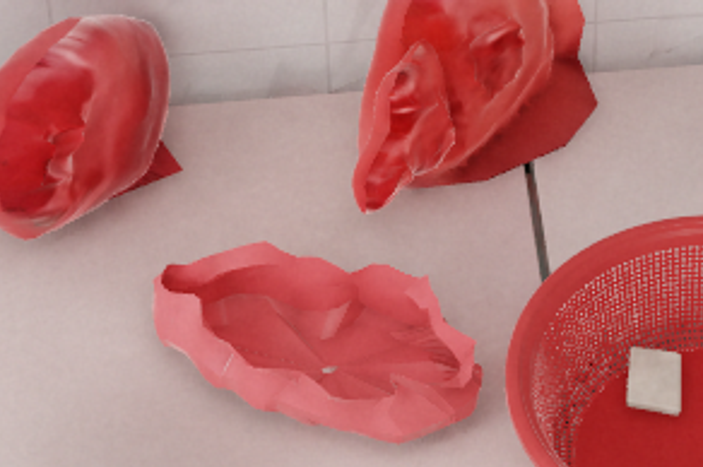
How about the pinkish-red bag @ <234, 328>, does it exceed 0.3 m across?
=> No
Looking at this photo, what's the depth of the red plastic bag @ <449, 107>? Use m. Roughly is fine.
=> About 2.9 m
What does the pinkish-red bag @ <234, 328> measure lengthwise? Use m. Roughly is fine.
=> About 0.3 m
Checking: how far is the pinkish-red bag @ <234, 328> from my camera right now? Use m. Roughly is fine.
=> About 2.9 m
